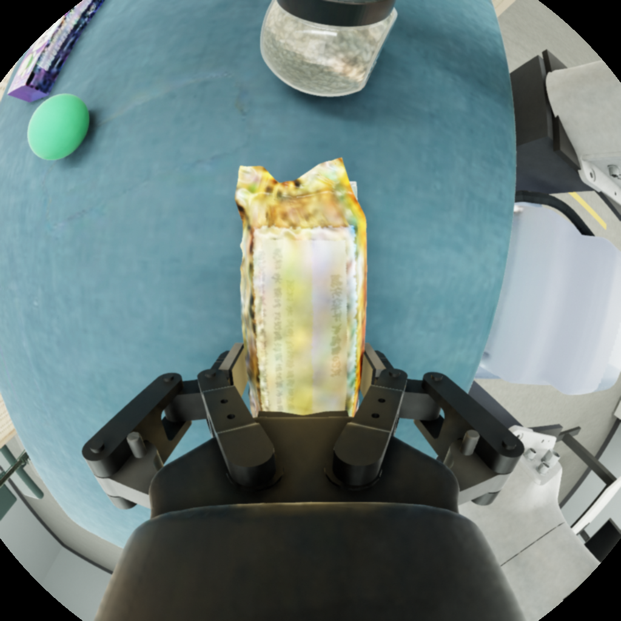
What's the depth to the green ball at (70, 139)?
(A) 12.2 cm
(B) 34.5 cm
(C) 17.3 cm
(D) 24.4 cm
Answer:
(A)
how much deeper in the frame is the surface at (390, 82) than the gold wrapped snack pack at (295, 252)
(A) 8.2 cm
(B) 4.1 cm
Answer:
(B)
Depth estimate for the surface at (67, 449), please.
(A) 108.6 cm
(B) 24.3 cm
(C) 51.4 cm
(D) 11.5 cm
Answer:
(B)
Using depth, how far is the green ball at (70, 139) from the gold wrapped snack pack at (295, 252)?
(A) 15.5 cm
(B) 22.9 cm
Answer:
(B)
What's the z-distance of the surface at (275, 371) from the camera?
(A) 7.1 cm
(B) 12.5 cm
(C) 22.1 cm
Answer:
(B)
